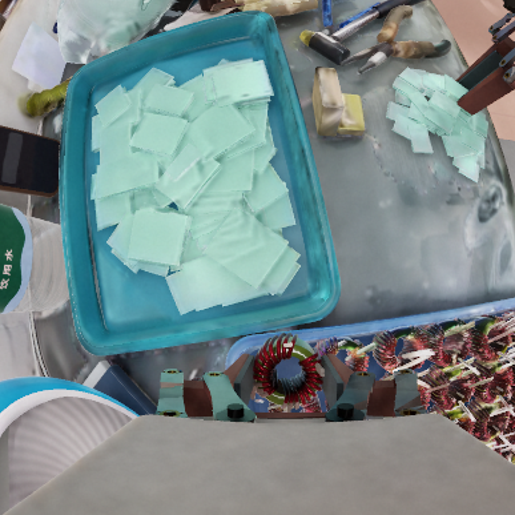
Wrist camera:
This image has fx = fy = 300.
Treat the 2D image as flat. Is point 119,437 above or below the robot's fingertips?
below
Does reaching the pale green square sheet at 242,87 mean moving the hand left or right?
left
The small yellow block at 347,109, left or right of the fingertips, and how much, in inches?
2.4 inches to the right
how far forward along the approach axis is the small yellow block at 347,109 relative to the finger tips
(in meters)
about 0.076 meters
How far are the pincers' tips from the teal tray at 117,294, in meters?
about 0.193 meters
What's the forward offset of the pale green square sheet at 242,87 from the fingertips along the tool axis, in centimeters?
about 5.7 centimeters
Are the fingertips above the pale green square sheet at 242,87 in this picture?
no
